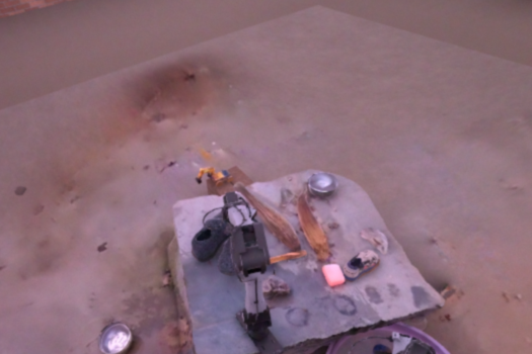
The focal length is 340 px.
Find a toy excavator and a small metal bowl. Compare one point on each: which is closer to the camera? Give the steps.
Toy excavator: pixel (215, 177), depth ≈ 200.5 cm
Small metal bowl: pixel (329, 184), depth ≈ 169.3 cm
Comparison: 169.3 < 200.5
Closer: small metal bowl
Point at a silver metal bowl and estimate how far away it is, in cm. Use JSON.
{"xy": [116, 335], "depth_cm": 159.8}
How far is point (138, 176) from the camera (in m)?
2.41
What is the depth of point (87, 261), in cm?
192.5
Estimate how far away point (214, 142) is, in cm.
260.6
